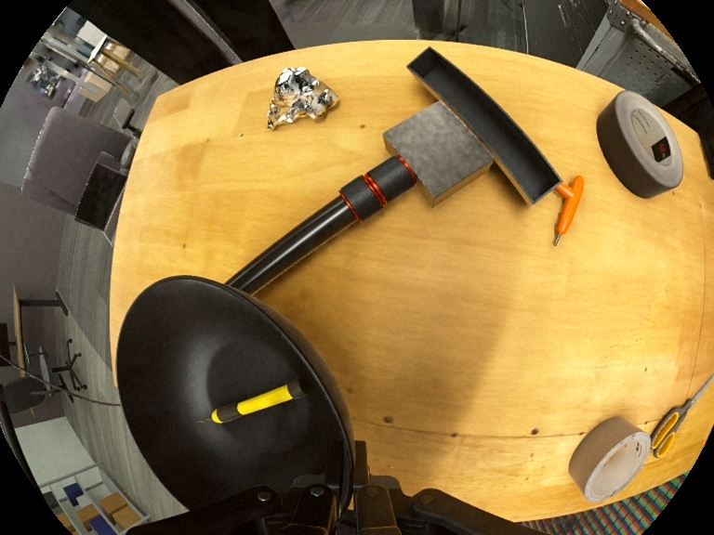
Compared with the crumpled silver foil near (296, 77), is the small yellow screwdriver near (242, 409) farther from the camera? no
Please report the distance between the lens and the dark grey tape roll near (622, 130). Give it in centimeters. 15.3 cm
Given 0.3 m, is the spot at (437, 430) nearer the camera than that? yes
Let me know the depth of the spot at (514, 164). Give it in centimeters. 21.1 cm
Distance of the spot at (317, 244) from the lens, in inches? 9.2 in
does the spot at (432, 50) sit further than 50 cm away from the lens no
